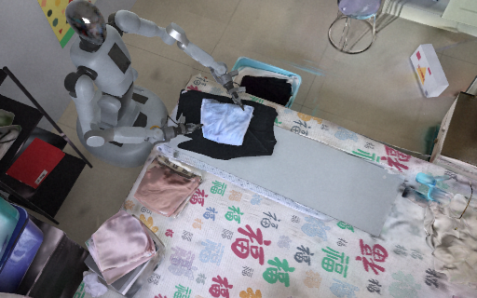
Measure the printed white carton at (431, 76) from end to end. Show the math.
True span ≈ 38.3 cm
Edge pixels: (419, 46), (439, 94)
Span in the image = √((439 - 419)² + (94 - 46)²) = 52 px
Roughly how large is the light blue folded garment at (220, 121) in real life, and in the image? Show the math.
True span ≈ 28.4 cm
Edge pixels: (201, 118), (247, 126)
Span in the image = √((247 - 201)² + (126 - 118)²) = 47 px
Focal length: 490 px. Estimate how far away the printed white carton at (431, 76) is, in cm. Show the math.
Depth = focal length · true span / span in the image = 490 · 38.3 / 52 = 360.9 cm
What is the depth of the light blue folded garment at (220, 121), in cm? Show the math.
Depth = focal length · true span / span in the image = 490 · 28.4 / 47 = 296.1 cm
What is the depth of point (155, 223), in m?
2.738
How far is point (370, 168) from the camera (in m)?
2.831
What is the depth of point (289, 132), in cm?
293.9
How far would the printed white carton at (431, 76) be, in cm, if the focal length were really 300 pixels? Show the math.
Depth = focal length · true span / span in the image = 300 · 38.3 / 52 = 221.0 cm
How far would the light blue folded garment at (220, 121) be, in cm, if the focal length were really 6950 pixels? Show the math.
Depth = focal length · true span / span in the image = 6950 · 28.4 / 47 = 4199.6 cm
